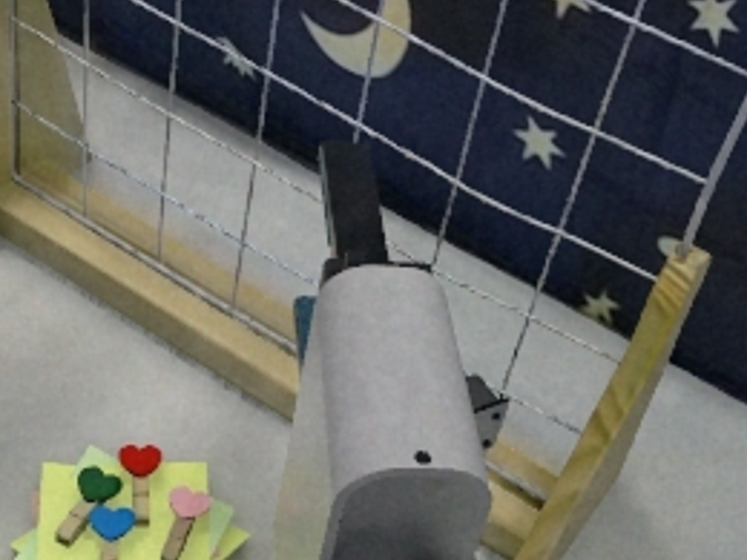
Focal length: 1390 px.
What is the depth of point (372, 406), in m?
0.415
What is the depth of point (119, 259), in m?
0.726
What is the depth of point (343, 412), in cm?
41.9
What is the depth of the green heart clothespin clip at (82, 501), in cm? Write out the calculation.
Physical size ≈ 3.7 cm
Edge pixels: (54, 533), (108, 474)
Size in pixels = √((108 − 54)² + (533 − 474)²) = 80 px
Distance = focal length × physical size ÷ size in pixels = 1390 × 3.7 ÷ 80 = 64.3 cm
